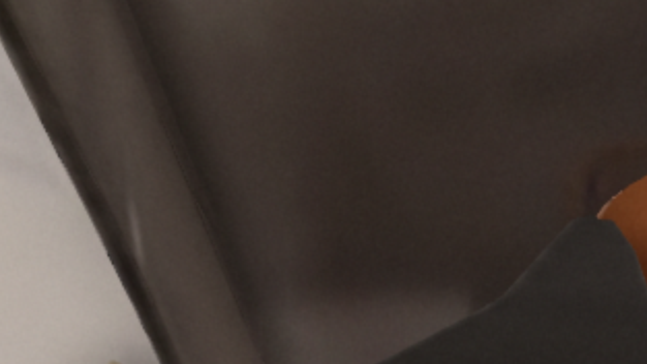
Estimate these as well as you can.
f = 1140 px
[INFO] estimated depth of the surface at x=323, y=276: 13.7 centimeters
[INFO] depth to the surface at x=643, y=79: 12.5 centimeters
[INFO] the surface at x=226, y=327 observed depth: 13.1 centimeters
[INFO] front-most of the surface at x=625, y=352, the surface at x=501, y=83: the surface at x=625, y=352
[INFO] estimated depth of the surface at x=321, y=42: 12.4 centimeters
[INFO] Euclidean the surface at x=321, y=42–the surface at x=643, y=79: 3.6 centimeters
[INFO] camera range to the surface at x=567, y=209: 13.3 centimeters
